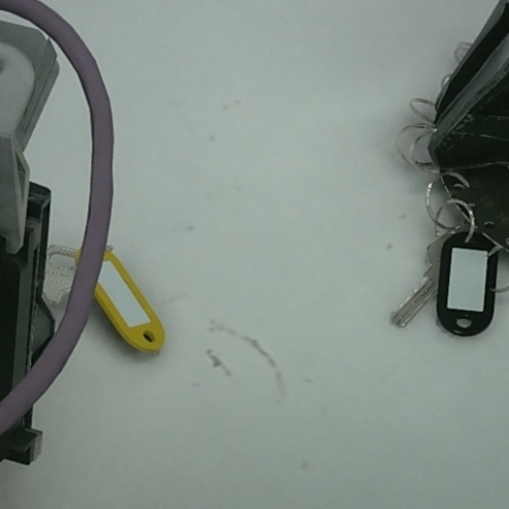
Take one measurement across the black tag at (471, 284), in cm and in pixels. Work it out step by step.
Physical size ≈ 2.2 cm
Edges: (438, 281), (496, 287)
Size in pixels = √((496 - 438)² + (287 - 281)²) = 58 px
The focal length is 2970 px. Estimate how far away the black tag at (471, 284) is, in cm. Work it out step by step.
Depth = focal length × physical size / size in pixels = 2970 × 2.2 / 58 = 112.7 cm
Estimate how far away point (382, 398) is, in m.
1.089
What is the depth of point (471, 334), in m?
1.107
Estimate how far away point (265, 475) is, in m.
1.064
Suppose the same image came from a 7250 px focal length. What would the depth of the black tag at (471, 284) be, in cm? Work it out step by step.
Depth = focal length × physical size / size in pixels = 7250 × 2.2 / 58 = 275.0 cm
